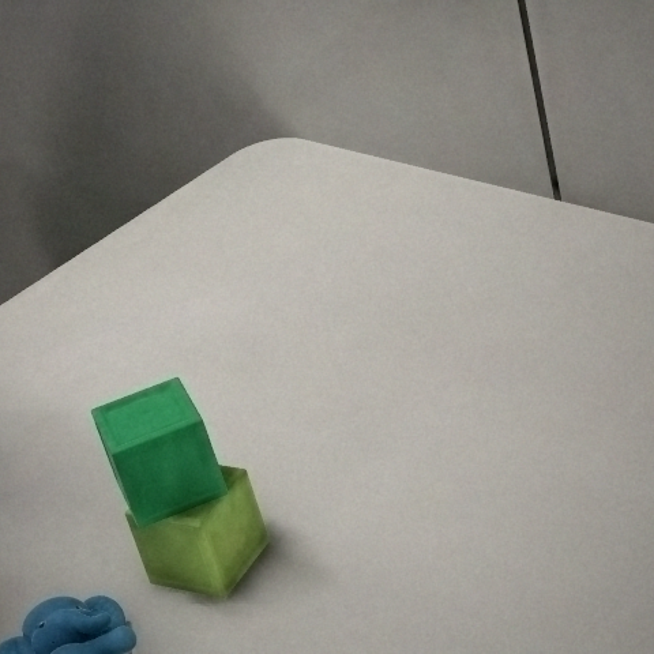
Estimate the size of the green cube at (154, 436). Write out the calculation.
True span ≈ 7.4 cm
Edge pixels: (137, 392), (183, 512)
Span in the image = √((183 - 137)² + (512 - 392)²) = 129 px
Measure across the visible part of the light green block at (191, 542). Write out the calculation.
True span ≈ 7.4 cm
Edge pixels: (141, 561), (261, 517)
Span in the image = √((261 - 141)² + (561 - 517)²) = 128 px
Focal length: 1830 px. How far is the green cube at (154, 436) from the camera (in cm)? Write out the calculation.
Depth = focal length · true span / span in the image = 1830 · 7.4 / 129 = 105.0 cm
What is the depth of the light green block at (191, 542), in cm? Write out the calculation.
Depth = focal length · true span / span in the image = 1830 · 7.4 / 128 = 105.8 cm
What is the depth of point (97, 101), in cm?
175.9
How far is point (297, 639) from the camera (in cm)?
100.9
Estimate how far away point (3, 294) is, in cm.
214.2
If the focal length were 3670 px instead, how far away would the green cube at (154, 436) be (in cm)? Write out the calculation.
Depth = focal length · true span / span in the image = 3670 · 7.4 / 129 = 210.5 cm
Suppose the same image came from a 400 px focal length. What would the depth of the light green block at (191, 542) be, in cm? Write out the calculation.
Depth = focal length · true span / span in the image = 400 · 7.4 / 128 = 23.1 cm
